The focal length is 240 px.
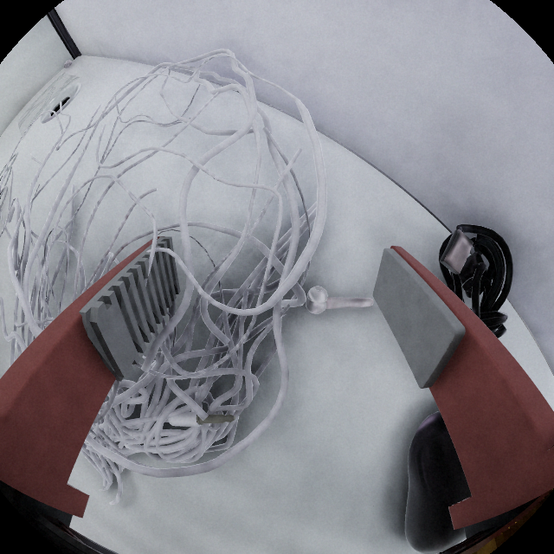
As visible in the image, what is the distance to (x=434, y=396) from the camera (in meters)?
0.041

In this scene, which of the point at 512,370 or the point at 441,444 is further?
the point at 441,444

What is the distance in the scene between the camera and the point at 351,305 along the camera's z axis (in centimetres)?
9.4

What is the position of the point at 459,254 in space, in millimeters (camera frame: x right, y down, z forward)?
(68, -9, 72)

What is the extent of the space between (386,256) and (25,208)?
0.483 feet

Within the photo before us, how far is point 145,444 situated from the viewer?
0.070m

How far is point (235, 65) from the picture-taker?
77mm

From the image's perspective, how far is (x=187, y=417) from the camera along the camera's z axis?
7.2 cm

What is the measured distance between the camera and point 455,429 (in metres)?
0.032

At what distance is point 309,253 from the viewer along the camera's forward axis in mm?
62

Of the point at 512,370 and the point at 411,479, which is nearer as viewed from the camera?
the point at 512,370

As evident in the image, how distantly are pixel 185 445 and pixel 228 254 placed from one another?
7.2 centimetres

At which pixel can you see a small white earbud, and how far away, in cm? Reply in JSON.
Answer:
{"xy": [313, 299], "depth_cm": 9.0}

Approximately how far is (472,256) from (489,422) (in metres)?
0.082

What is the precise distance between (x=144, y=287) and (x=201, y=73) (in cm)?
15.3

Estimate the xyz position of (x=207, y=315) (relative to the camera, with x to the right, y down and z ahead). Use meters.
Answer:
(-0.021, 0.012, 0.070)

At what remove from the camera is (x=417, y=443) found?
0.077 meters
